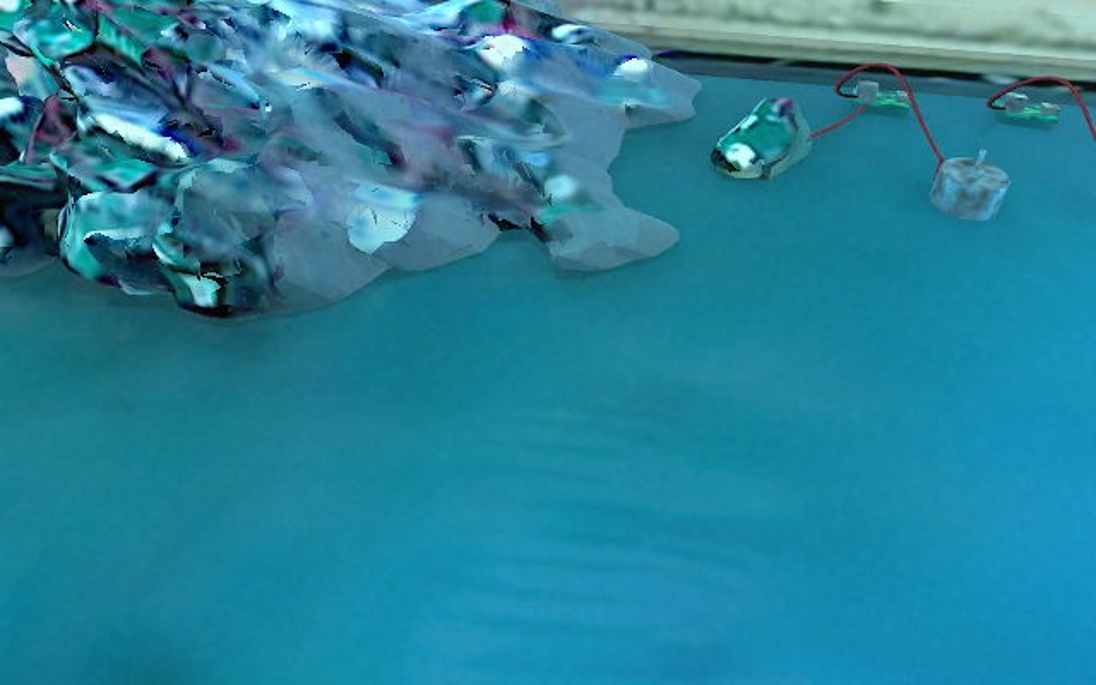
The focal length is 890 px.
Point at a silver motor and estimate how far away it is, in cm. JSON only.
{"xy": [951, 187], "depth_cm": 31.2}
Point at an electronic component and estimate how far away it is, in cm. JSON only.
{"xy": [764, 142], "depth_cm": 33.0}
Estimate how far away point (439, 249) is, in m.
0.279
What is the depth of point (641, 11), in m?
0.427
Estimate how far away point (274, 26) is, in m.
0.289
